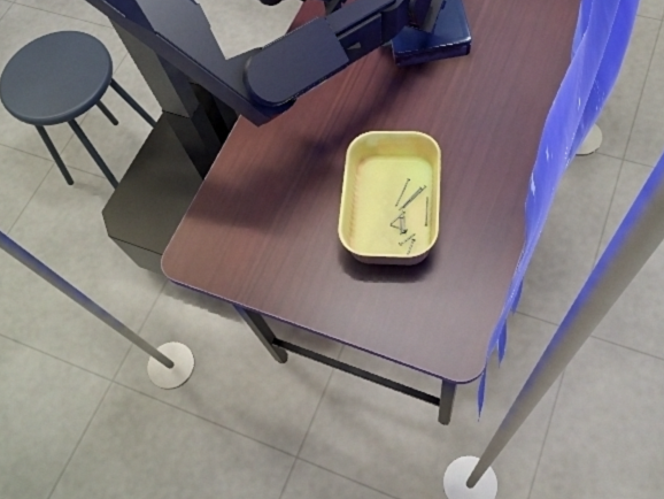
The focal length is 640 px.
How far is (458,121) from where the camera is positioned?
1222 millimetres

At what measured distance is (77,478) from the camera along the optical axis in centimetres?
176.5

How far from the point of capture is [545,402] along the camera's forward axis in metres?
1.682

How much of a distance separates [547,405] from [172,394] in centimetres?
104.8

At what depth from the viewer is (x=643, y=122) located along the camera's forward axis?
2.018 meters

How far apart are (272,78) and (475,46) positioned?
0.546 metres

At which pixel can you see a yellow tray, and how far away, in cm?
(377,190), 117.5 cm

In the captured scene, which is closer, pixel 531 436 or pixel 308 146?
pixel 308 146

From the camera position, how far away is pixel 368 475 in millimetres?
1664

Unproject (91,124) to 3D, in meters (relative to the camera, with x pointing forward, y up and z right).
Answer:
(2.309, 0.442, -0.855)

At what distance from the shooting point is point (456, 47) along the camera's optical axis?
4.149 feet

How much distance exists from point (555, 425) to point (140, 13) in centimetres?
139.3

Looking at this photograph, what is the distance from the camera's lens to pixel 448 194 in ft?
3.790

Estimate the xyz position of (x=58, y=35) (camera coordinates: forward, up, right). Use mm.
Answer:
(1864, 611, -781)

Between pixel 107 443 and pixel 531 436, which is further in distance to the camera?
pixel 107 443

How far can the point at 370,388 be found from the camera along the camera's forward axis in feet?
5.788

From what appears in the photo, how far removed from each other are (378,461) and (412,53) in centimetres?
103.9

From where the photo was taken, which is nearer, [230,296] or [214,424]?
[230,296]
